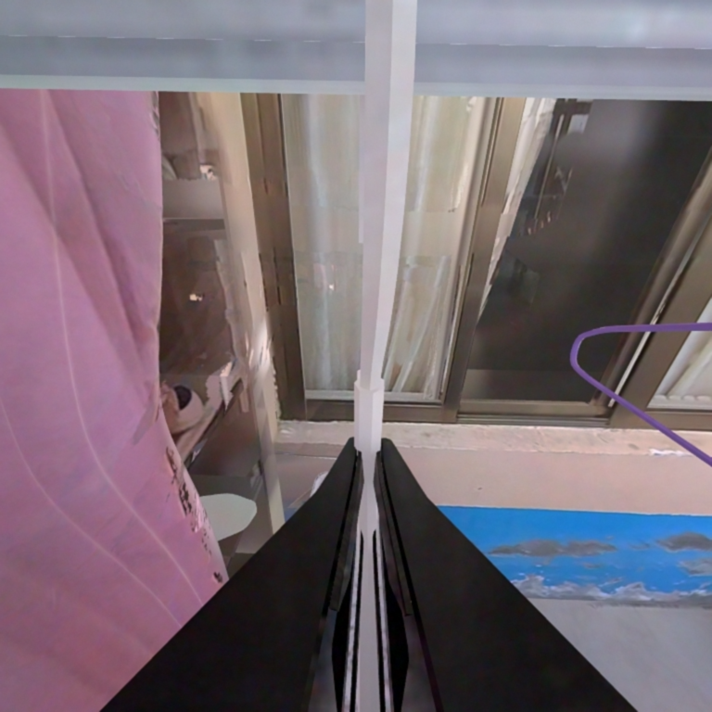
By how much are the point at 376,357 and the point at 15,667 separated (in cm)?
32.1

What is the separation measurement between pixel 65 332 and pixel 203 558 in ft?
1.152

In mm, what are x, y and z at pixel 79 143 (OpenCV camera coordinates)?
(-196, -151, 209)

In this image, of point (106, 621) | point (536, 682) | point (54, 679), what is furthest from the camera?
point (106, 621)

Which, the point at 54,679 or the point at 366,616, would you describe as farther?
the point at 54,679

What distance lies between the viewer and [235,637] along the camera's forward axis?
33 mm

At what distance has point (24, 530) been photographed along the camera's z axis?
0.605 ft

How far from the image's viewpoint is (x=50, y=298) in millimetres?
181

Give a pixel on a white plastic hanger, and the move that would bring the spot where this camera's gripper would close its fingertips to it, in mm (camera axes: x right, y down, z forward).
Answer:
(387, 81), offset (0, -60, -67)

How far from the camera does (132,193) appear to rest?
0.244 metres

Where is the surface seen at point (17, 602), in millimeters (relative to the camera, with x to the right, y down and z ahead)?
(-201, 146, 175)

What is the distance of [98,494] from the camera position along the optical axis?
230 mm

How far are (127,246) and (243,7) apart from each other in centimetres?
25.5

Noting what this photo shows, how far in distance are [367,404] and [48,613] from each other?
283 millimetres

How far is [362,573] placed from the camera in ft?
0.246

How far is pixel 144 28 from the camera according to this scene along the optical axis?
0.173ft

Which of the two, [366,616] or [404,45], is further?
[366,616]

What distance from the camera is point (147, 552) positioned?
28.9cm

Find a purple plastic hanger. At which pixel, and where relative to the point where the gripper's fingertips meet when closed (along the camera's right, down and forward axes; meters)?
[702, 325], offset (0.235, -0.053, 0.106)
